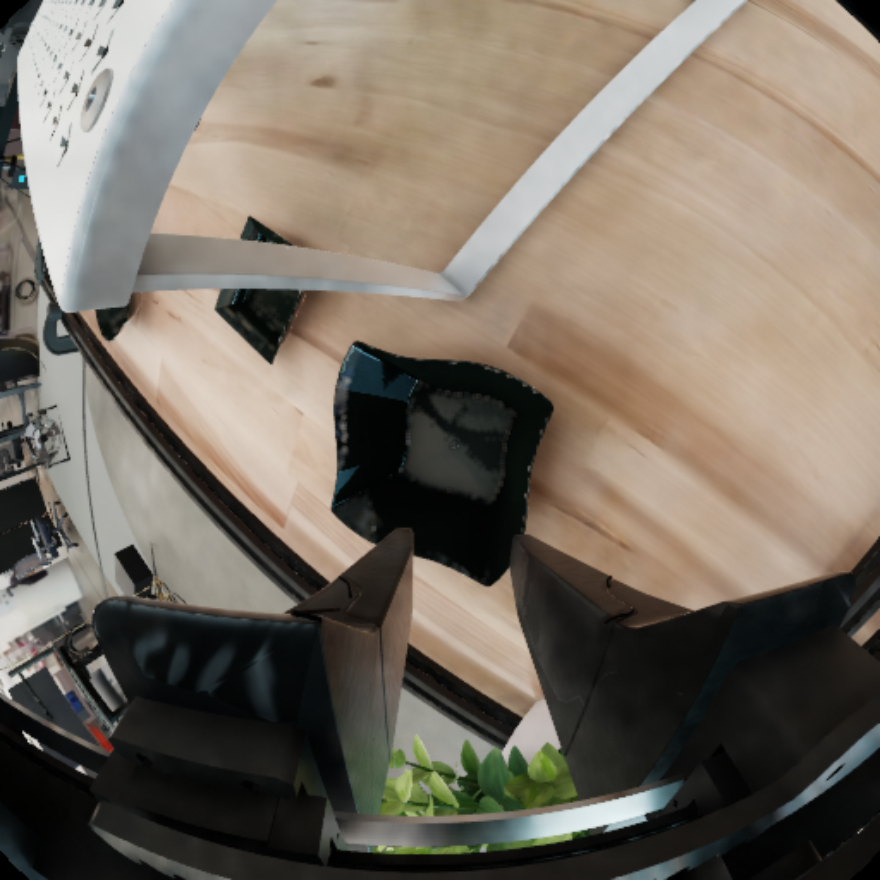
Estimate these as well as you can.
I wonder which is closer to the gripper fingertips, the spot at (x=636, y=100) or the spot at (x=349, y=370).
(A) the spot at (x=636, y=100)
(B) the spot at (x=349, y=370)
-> B
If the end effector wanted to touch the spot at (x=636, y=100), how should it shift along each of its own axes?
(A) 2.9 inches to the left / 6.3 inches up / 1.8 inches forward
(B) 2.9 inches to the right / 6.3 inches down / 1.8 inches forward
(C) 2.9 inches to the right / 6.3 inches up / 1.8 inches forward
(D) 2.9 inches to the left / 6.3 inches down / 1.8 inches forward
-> C
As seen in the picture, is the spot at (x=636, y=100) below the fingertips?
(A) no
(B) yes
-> A
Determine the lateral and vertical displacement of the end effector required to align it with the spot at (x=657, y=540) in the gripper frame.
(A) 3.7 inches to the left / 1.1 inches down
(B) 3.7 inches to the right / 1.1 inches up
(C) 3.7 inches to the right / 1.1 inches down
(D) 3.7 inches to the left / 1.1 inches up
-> C
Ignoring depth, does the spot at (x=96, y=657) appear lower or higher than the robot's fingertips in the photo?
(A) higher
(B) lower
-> B
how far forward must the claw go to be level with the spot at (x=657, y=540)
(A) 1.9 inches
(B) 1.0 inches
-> A
